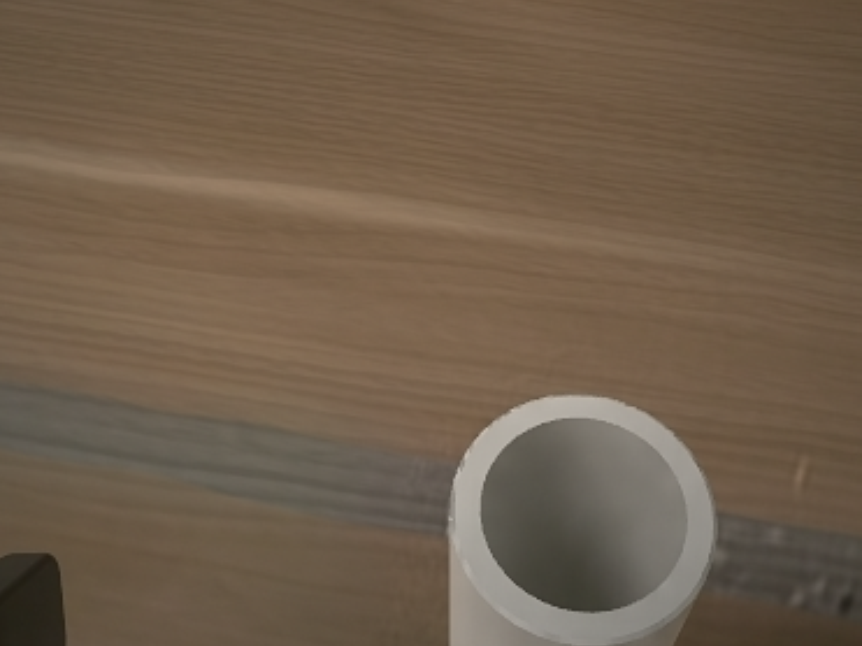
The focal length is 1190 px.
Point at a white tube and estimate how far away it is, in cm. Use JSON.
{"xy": [563, 477], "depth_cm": 13.5}
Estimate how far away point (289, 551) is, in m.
0.320
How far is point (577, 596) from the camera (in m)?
0.165
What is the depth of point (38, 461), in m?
0.340
